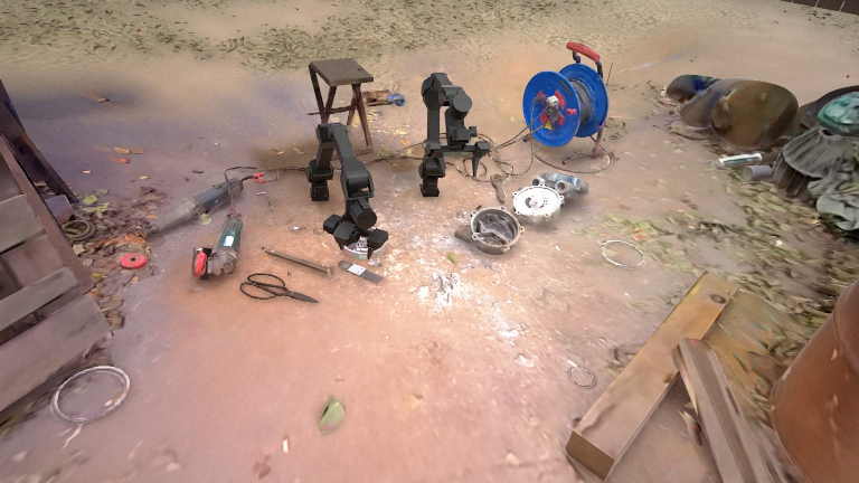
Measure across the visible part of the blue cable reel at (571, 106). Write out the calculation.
Actual size ≈ 35.8 cm
Endpoints: (538, 140), (602, 76)
Size in pixels = sqrt((602 - 538)^2 + (140 - 76)^2) = 91 px
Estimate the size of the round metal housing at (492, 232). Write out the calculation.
Actual size ≈ 17.7 cm
Endpoints: (470, 214), (512, 248)
Size in pixels = sqrt((512 - 470)^2 + (248 - 214)^2) = 54 px
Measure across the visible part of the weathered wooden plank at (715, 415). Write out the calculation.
Actual size ≈ 9.2 cm
Endpoints: (700, 423), (739, 405)
Size in pixels = sqrt((739 - 700)^2 + (423 - 405)^2) = 43 px
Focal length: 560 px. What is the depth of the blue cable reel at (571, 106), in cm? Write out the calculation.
Distance = focal length * actual size / size in pixels = 560 * 35.8 / 91 = 220.3 cm
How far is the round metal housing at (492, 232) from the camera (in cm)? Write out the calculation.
Distance = focal length * actual size / size in pixels = 560 * 17.7 / 54 = 183.6 cm
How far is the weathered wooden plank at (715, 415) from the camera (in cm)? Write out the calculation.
Distance = focal length * actual size / size in pixels = 560 * 9.2 / 43 = 119.8 cm
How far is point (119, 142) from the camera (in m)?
2.16
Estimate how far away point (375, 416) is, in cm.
127.3
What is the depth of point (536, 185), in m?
2.08
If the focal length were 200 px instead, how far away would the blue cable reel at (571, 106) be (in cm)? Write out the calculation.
Distance = focal length * actual size / size in pixels = 200 * 35.8 / 91 = 78.7 cm
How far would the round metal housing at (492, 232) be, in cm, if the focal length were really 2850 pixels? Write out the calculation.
Distance = focal length * actual size / size in pixels = 2850 * 17.7 / 54 = 934.2 cm
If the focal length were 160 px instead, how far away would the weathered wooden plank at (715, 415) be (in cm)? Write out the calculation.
Distance = focal length * actual size / size in pixels = 160 * 9.2 / 43 = 34.2 cm
